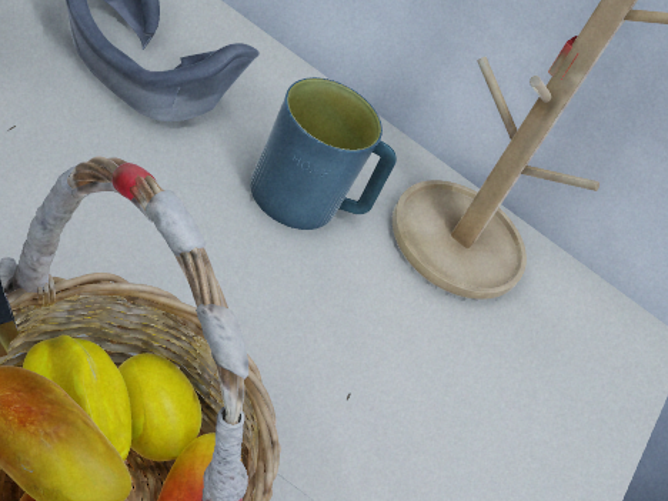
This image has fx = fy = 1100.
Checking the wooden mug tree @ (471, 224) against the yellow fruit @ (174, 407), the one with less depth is the yellow fruit.
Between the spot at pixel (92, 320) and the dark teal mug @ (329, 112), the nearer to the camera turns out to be the spot at pixel (92, 320).
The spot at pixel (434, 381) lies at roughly 85 centimetres from the camera.
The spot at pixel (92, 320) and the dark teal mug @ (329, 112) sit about 30 centimetres from each other.
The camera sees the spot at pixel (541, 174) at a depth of 88 centimetres.
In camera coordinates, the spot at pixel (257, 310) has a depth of 83 centimetres.
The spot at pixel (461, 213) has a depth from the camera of 98 centimetres.
